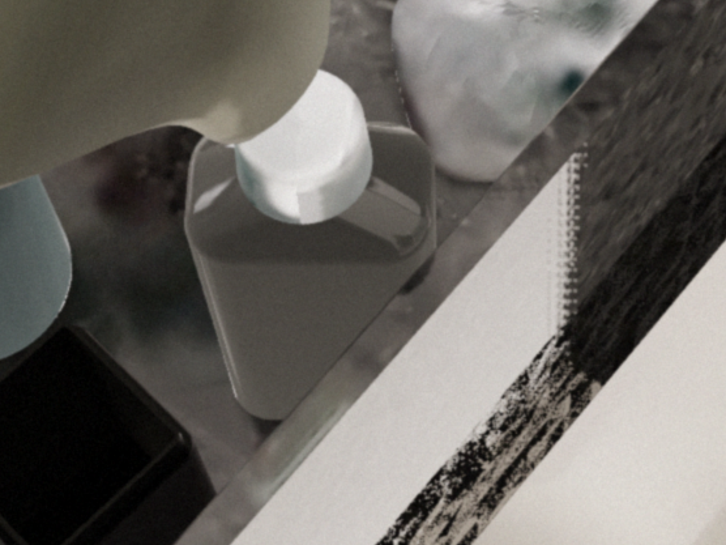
- If you stretched a string from pixel (81, 335) straight to pixel (62, 79), how long would it be (cm)? Return JSON.
- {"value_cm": 27.5}
- Camera distance of pixel (200, 118) (cm)? Return JSON.
- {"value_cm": 47.6}
- From where the camera stands, is pixel (62, 79) or pixel (63, 450) closer? Return JSON.
- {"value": "pixel (62, 79)"}
- Is it more than 35 centimetres from the camera to pixel (77, 431)? Return JSON.
- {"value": true}
- Tell me the distance between pixel (337, 122) and pixel (77, 431). [cm] Return JSON.
- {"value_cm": 20.7}
